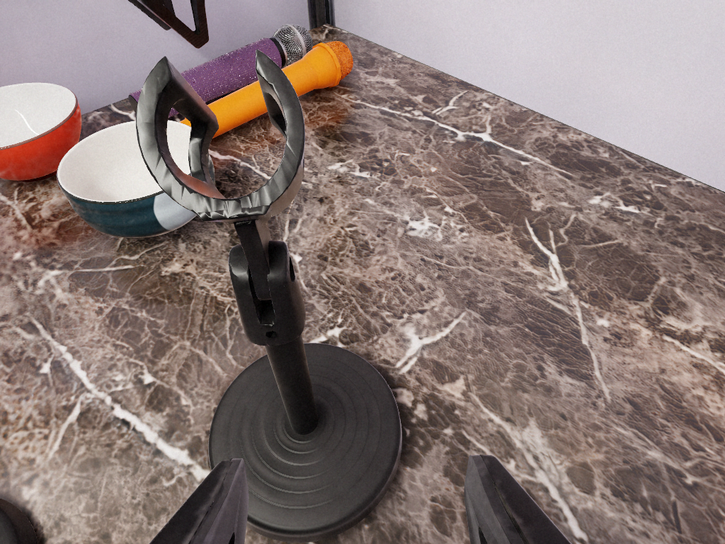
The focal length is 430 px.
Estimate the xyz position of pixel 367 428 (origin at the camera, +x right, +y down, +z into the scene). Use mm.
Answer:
(3, 90, 249)

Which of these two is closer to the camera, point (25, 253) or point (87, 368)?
point (87, 368)

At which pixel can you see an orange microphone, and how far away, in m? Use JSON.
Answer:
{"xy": [333, 56], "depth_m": 0.505}

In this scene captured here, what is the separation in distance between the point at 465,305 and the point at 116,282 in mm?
273

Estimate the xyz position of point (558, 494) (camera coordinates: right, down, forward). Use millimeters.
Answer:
(110, 125, 244)

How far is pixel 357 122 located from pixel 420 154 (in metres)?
0.09

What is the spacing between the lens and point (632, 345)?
306 millimetres

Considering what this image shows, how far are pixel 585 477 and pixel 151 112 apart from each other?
0.28 m

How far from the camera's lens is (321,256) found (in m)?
0.36

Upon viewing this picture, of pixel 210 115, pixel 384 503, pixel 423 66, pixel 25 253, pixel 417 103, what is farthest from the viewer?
pixel 423 66

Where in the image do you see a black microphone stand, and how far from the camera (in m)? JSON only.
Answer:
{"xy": [311, 461], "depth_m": 0.236}

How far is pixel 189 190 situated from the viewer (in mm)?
101

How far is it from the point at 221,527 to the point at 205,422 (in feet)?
0.68

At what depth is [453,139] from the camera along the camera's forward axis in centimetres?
47.1

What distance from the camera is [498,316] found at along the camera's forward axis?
322 millimetres

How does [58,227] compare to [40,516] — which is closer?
[40,516]

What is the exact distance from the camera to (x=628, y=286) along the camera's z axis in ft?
1.12

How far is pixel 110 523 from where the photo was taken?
0.23m

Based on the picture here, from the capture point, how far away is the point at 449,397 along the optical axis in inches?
11.04
